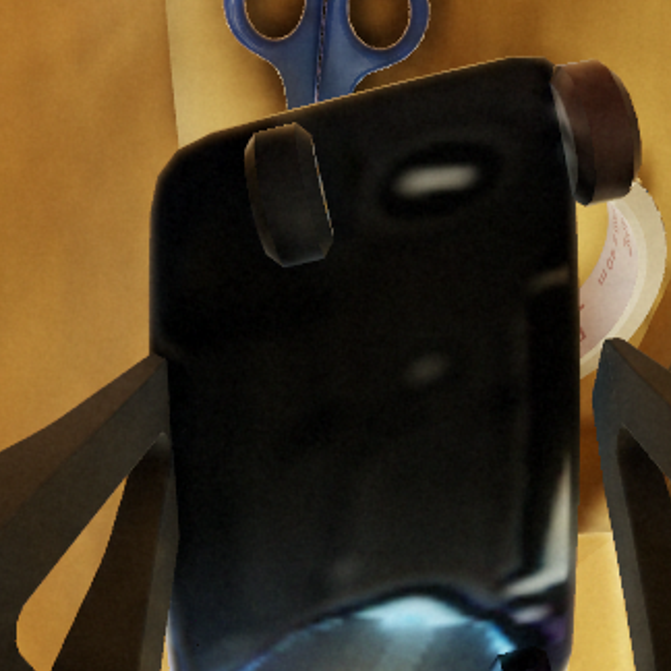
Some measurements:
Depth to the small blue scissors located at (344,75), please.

~18.0 cm

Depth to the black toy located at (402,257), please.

~10.2 cm

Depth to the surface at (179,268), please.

~10.4 cm

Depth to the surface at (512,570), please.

~10.8 cm

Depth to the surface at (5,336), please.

~13.9 cm

